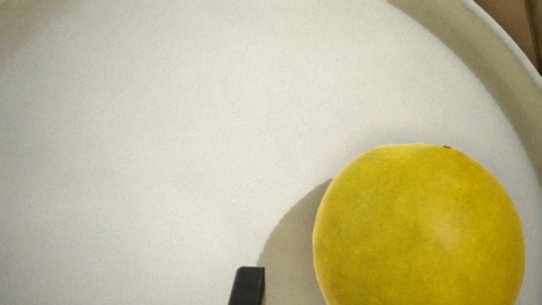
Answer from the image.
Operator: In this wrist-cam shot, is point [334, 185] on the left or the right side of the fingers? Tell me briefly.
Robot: Left, as far as I can tell.
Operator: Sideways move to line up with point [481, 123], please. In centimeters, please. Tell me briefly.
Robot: Roughly 3.0 cm to the right for point [481, 123].
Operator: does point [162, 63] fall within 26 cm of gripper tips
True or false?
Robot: true
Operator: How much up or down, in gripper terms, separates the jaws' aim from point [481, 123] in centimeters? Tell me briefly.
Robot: Nudge it 3.2 cm up.
